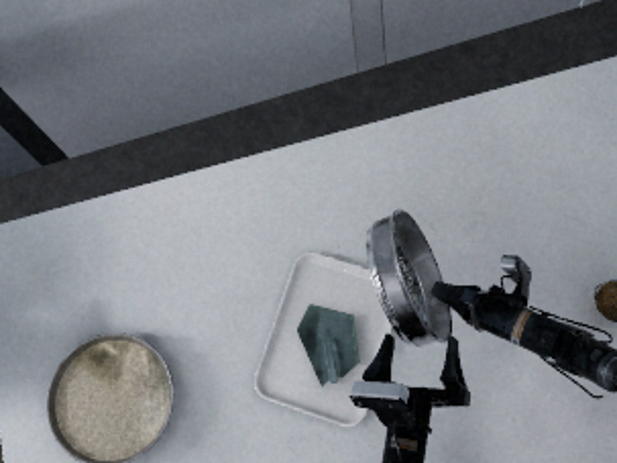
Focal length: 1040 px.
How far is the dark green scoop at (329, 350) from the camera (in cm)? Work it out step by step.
Real size ~ 12.7 cm
Edges: (323, 308), (334, 383)
Size in the image = sqrt((334 - 323)**2 + (383 - 308)**2) = 76 px
Distance from the camera = focal length * real size / size in the image = 1040 * 12.7 / 76 = 173.8 cm
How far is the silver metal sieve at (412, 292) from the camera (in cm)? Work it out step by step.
Real size ~ 19.2 cm
Edges: (382, 218), (432, 342)
Size in the image = sqrt((432 - 382)**2 + (342 - 218)**2) = 134 px
Distance from the camera = focal length * real size / size in the image = 1040 * 19.2 / 134 = 149.0 cm
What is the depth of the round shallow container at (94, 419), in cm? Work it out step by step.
Real size ~ 21.5 cm
Edges: (47, 399), (174, 399)
Size in the image = 174 - 47 = 127 px
Distance from the camera = focal length * real size / size in the image = 1040 * 21.5 / 127 = 176.1 cm
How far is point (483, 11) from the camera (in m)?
2.638
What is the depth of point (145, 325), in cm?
179.7
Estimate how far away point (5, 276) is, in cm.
185.3
